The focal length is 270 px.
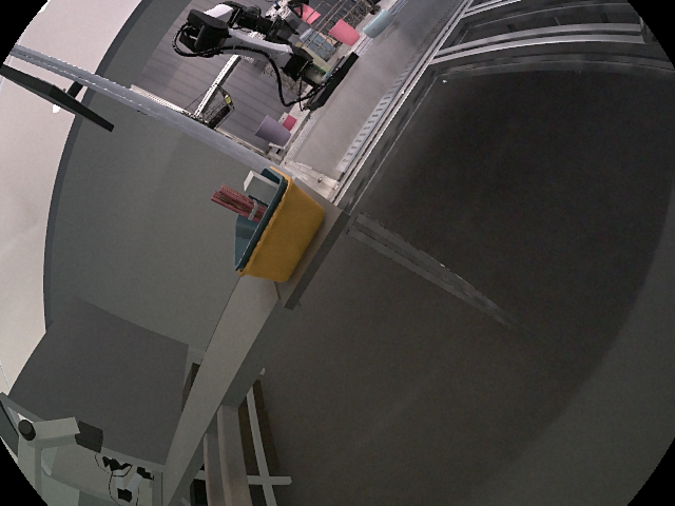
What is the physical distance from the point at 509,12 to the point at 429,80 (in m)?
0.152

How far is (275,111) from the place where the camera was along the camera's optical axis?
133.8 centimetres

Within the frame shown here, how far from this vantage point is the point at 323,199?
12.63 inches

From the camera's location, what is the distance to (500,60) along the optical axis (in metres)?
0.176

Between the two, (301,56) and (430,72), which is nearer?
(430,72)

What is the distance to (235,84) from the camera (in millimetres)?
1196

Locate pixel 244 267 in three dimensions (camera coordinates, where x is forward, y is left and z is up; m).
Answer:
(0.277, 0.102, -0.016)

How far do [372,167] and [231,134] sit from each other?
4.354ft

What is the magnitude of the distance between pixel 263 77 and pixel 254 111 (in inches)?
8.22

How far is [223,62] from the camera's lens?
111.2cm

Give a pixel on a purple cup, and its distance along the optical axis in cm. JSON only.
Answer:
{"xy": [277, 131], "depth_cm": 77.1}

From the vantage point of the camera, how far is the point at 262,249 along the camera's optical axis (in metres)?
0.270

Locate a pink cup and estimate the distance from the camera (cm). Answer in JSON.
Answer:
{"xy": [344, 28], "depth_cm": 71.3}

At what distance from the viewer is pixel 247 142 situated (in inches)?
53.55

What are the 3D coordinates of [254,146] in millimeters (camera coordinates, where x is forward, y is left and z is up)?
(1381, 473, 612)

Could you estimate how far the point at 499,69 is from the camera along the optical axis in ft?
0.593

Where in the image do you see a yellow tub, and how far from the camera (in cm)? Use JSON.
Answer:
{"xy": [283, 226], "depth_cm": 27.0}

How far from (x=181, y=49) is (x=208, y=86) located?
0.311m

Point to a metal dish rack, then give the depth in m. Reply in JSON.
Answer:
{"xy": [377, 8], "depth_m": 0.789}

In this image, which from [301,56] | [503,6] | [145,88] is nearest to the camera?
[503,6]
